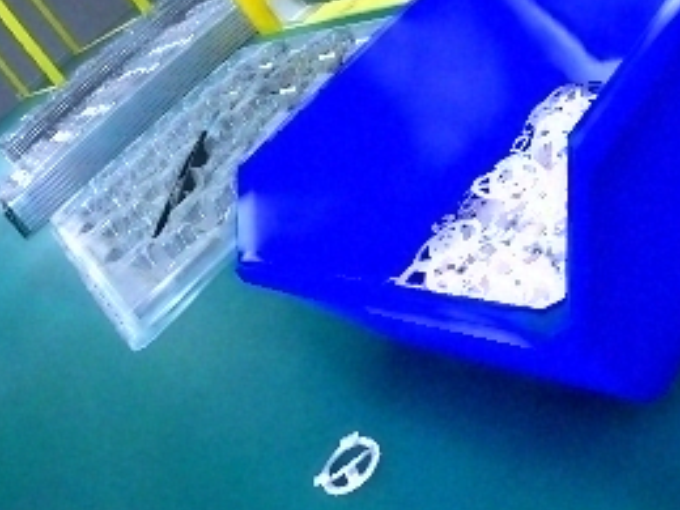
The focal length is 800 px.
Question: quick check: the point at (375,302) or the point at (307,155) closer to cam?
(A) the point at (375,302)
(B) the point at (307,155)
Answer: A

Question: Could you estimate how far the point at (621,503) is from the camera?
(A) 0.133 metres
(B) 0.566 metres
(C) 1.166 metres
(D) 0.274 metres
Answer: A

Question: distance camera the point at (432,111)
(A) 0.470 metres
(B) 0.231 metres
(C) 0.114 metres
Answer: B

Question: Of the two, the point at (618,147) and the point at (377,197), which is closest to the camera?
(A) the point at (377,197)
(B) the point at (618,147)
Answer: B

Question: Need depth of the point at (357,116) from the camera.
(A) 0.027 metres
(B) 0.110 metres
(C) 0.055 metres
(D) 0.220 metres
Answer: D

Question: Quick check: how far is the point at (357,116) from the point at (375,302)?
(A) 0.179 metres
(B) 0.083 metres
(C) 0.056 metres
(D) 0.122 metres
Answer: B

